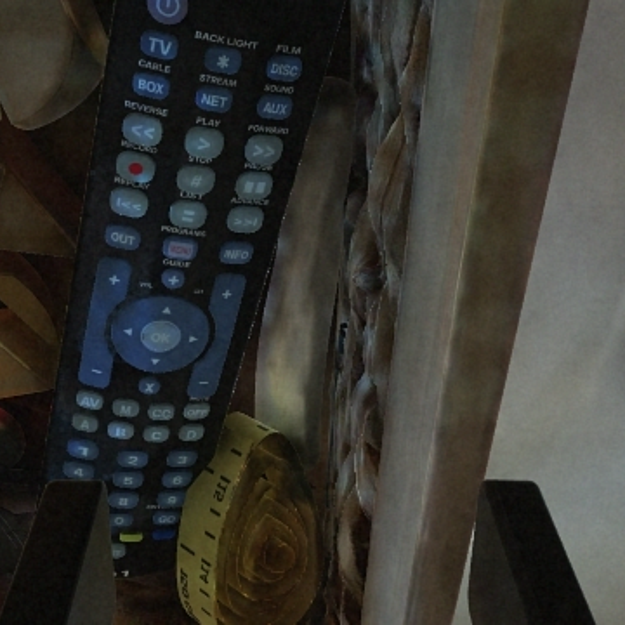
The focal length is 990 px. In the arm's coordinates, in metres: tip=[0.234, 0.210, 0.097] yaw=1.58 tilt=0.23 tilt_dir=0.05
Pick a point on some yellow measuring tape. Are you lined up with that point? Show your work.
Yellow measuring tape: pixel (235, 500)
Spot straight below the gripper: (276, 113)
Error right in the image ≈ -0.012 m
Error up in the image ≈ -0.120 m
Image right, in the arm's axes = (cos(yaw), sin(yaw)) = (cos(1.58), sin(1.58)) = (-0.009, 1.000)
Image up, in the arm's axes = (-sin(yaw), cos(yaw)) = (-1.000, -0.009)
Move = error right × image right + error up × image up = -0.012 × (-0.009, 1.000) + (-0.120) × (-1.000, -0.009) = (0.120, -0.011) m
Goal = tip + move = (0.234, 0.210) + (0.120, -0.011) = (0.354, 0.199) m
Distance to move = √(0.120² + (-0.011)²) = 0.121 m
Lined up (within 0.02 m)? 0.121 ≥ 0.02, so no
